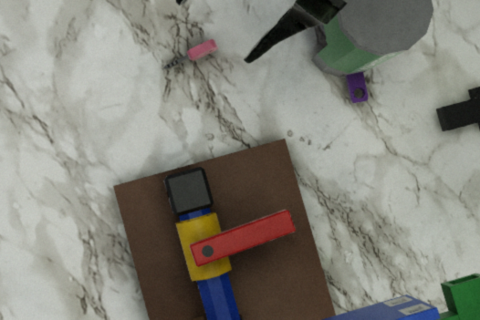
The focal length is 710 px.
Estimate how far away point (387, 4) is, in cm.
53.0
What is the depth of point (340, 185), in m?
0.639
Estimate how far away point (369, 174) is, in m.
0.641
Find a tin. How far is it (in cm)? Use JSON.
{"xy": [391, 16], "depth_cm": 52.9}
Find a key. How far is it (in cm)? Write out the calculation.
Location: (201, 50)
Endpoints: (164, 69), (216, 43)
Apparent size = √((216 - 164)² + (69 - 43)²) = 58 px
True size ≈ 5.2 cm
Distance = focal length · true size / apparent size = 710 · 5.2 / 58 = 63.7 cm
